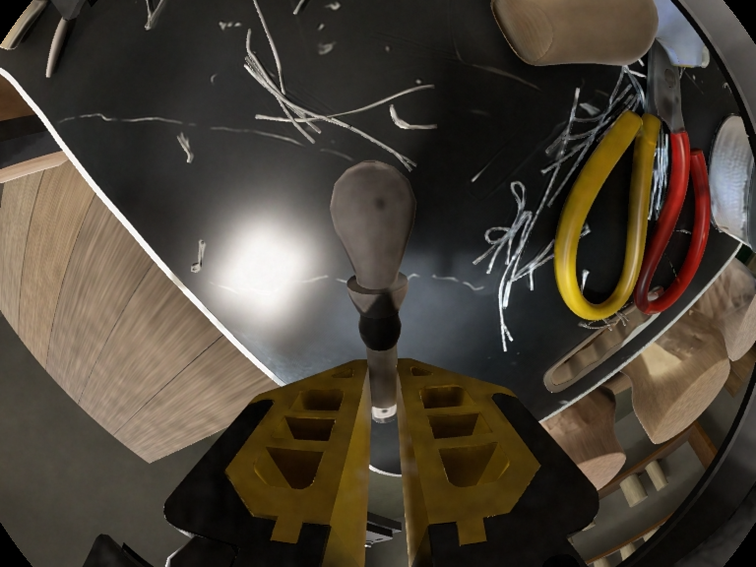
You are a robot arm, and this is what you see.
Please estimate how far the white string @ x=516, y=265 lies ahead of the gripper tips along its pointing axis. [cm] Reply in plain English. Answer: In the gripper's forward direction, the gap from the tips to the white string @ x=516, y=265 measures 5.1 cm.
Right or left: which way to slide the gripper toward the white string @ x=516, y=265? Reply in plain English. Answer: The side of the gripper that the white string @ x=516, y=265 is on is the right.
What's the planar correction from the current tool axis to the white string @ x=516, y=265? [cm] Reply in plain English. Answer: Aligning the claw with the white string @ x=516, y=265 in the end effector's frame takes 6.2 cm to the right and 1.3 cm up.
